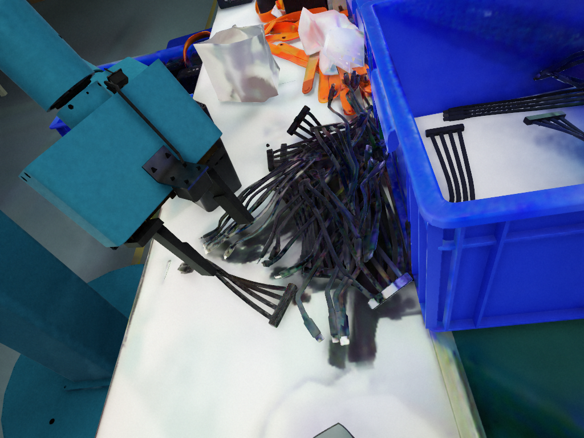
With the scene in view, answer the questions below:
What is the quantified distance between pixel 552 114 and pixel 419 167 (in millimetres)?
328

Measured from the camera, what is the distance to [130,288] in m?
1.120

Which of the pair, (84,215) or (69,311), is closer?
(84,215)

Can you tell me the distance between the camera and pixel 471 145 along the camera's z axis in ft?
1.705

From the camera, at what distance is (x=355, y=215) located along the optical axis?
436 millimetres

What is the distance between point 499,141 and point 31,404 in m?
1.162

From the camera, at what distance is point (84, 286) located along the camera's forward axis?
0.854 m

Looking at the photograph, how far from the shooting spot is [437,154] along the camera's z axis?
0.521 metres

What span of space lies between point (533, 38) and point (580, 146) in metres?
0.154

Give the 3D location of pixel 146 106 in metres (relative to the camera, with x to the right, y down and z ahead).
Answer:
(-0.119, -0.092, 0.315)

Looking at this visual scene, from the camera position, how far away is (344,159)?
0.475 metres

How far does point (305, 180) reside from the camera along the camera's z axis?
491 mm

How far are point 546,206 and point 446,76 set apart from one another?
0.374m

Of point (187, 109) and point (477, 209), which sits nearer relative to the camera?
point (477, 209)

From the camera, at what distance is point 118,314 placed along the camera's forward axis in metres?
0.955

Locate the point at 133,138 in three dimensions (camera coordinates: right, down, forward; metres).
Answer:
(-0.126, -0.064, 0.306)

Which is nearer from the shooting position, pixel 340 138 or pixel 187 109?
pixel 187 109
